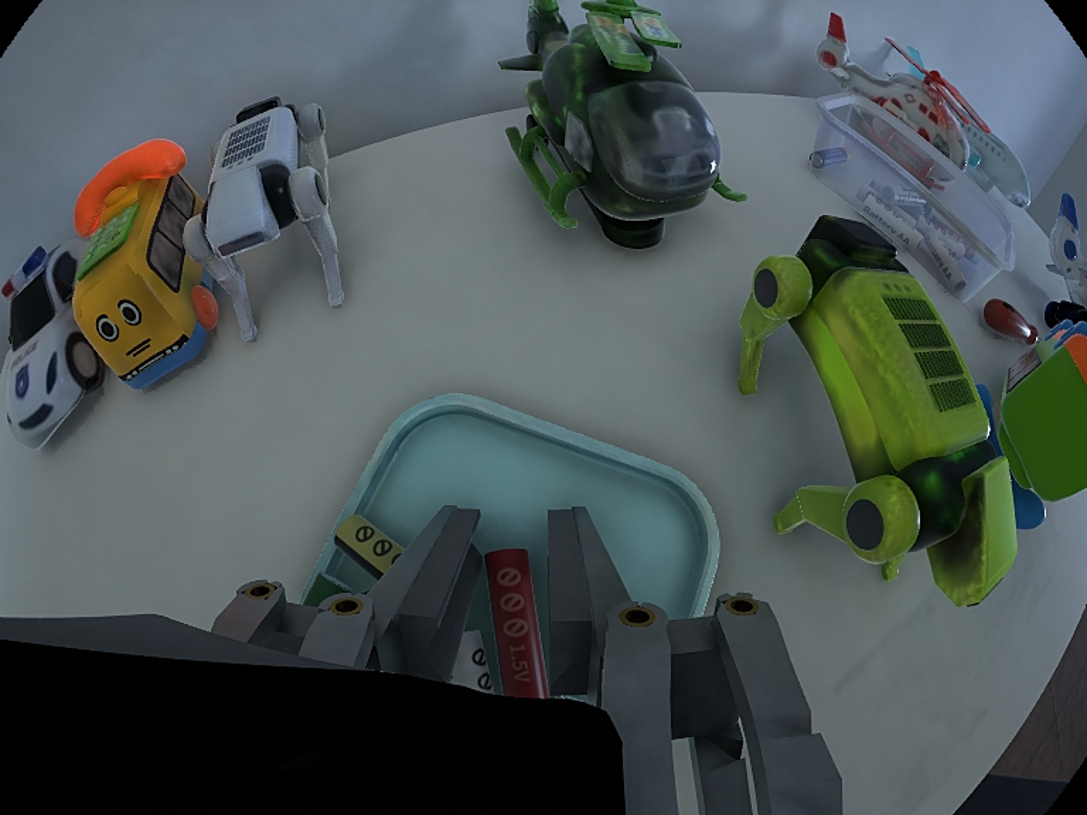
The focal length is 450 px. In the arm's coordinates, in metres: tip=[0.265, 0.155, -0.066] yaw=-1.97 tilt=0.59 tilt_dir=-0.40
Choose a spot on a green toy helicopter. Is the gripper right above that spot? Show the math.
Green toy helicopter: pixel (617, 75)
Spot straight below the gripper: (516, 545)
Gap right in the image: about 0.038 m
Gap up in the image: about 0.162 m
Image right, in the arm's axes = (cos(yaw), sin(yaw)) = (cos(-1.97), sin(-1.97)) = (-0.389, -0.921)
Image up, in the arm's axes = (-sin(yaw), cos(yaw)) = (0.921, -0.389)
Move = gap right * image right + gap up * image up = 0.038 * (-0.389, -0.921) + 0.162 * (0.921, -0.389) = (0.134, -0.098) m
New position = tip + move = (0.265, 0.155) + (0.134, -0.098) = (0.399, 0.057) m
Distance to move = sqrt(0.134^2 + (-0.098)^2) = 0.166 m
Lined up (within 0.02 m)? 0.166 >= 0.02, so no
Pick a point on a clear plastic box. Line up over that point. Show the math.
Clear plastic box: pixel (919, 190)
Spot straight below the gripper: (516, 545)
Gap right in the image: about 0.245 m
Gap up in the image: about 0.184 m
Image right, in the arm's axes = (cos(yaw), sin(yaw)) = (cos(-1.97), sin(-1.97)) = (-0.389, -0.921)
Image up, in the arm's axes = (-sin(yaw), cos(yaw)) = (0.921, -0.389)
Move = gap right * image right + gap up * image up = 0.245 * (-0.389, -0.921) + 0.184 * (0.921, -0.389) = (0.074, -0.297) m
New position = tip + move = (0.265, 0.155) + (0.074, -0.297) = (0.339, -0.142) m
Distance to move = sqrt(0.074^2 + (-0.297)^2) = 0.306 m
Lined up to begin with (within 0.02 m)? 0.306 >= 0.02, so no
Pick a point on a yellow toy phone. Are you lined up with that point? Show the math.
Yellow toy phone: pixel (126, 319)
Spot straight below the gripper: (516, 545)
Gap right in the image: about -0.185 m
Gap up in the image: about 0.075 m
Image right, in the arm's axes = (cos(yaw), sin(yaw)) = (cos(-1.97), sin(-1.97)) = (-0.389, -0.921)
Image up, in the arm's axes = (-sin(yaw), cos(yaw)) = (0.921, -0.389)
Move = gap right * image right + gap up * image up = -0.185 * (-0.389, -0.921) + 0.075 * (0.921, -0.389) = (0.141, 0.141) m
New position = tip + move = (0.265, 0.155) + (0.141, 0.141) = (0.406, 0.296) m
Distance to move = sqrt(0.141^2 + 0.141^2) = 0.199 m
Lined up (within 0.02 m)? 0.199 >= 0.02, so no
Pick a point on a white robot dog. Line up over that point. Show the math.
White robot dog: pixel (265, 170)
Spot straight below the gripper: (516, 545)
Gap right in the image: about -0.111 m
Gap up in the image: about 0.131 m
Image right, in the arm's axes = (cos(yaw), sin(yaw)) = (cos(-1.97), sin(-1.97)) = (-0.389, -0.921)
Image up, in the arm's axes = (-sin(yaw), cos(yaw)) = (0.921, -0.389)
Move = gap right * image right + gap up * image up = -0.111 * (-0.389, -0.921) + 0.131 * (0.921, -0.389) = (0.164, 0.051) m
New position = tip + move = (0.265, 0.155) + (0.164, 0.051) = (0.429, 0.206) m
Distance to move = sqrt(0.164^2 + 0.051^2) = 0.172 m
Lined up to begin with (within 0.02 m)? 0.172 >= 0.02, so no
